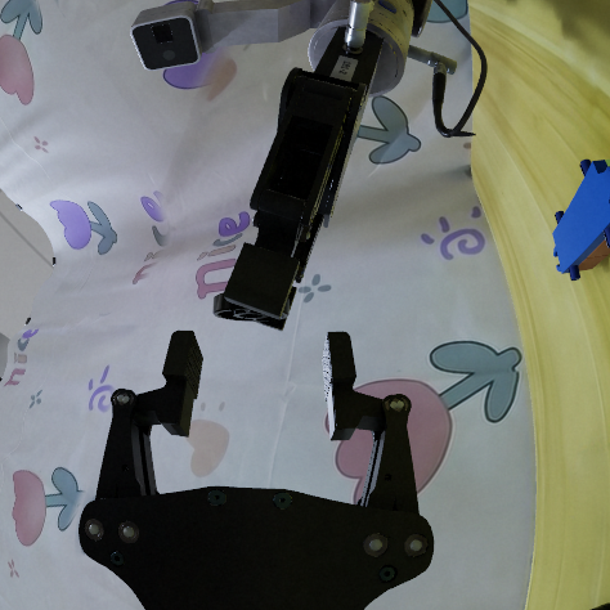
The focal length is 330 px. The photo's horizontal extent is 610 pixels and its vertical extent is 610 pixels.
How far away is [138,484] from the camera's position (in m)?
0.071

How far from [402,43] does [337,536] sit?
210mm

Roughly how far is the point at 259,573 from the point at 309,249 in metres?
0.120

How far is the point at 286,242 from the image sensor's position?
0.097 meters

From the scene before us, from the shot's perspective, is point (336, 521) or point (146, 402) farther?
point (146, 402)

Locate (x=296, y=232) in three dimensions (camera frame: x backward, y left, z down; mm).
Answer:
(-93, 2, -21)

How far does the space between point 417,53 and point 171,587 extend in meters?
0.261

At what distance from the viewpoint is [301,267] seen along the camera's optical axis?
0.452 ft

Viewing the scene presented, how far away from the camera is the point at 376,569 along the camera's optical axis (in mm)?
58

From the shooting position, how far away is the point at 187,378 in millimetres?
98

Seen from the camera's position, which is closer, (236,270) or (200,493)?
(200,493)

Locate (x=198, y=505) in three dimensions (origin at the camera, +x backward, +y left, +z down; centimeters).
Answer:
(-6.7, 2.5, 5.0)

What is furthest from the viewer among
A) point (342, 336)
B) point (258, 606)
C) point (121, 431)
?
point (342, 336)

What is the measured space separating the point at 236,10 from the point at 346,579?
258 mm

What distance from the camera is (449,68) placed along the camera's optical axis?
0.151 meters

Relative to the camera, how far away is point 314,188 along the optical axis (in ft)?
0.282

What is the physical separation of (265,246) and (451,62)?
174 mm

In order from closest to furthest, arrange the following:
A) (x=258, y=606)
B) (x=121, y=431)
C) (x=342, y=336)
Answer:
1. (x=258, y=606)
2. (x=121, y=431)
3. (x=342, y=336)

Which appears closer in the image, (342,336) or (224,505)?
(224,505)

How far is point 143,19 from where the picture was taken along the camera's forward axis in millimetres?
123

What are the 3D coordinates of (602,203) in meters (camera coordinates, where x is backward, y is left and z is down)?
(-0.103, -0.142, -0.042)

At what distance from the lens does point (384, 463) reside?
0.263 feet

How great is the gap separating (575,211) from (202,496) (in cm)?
21.5
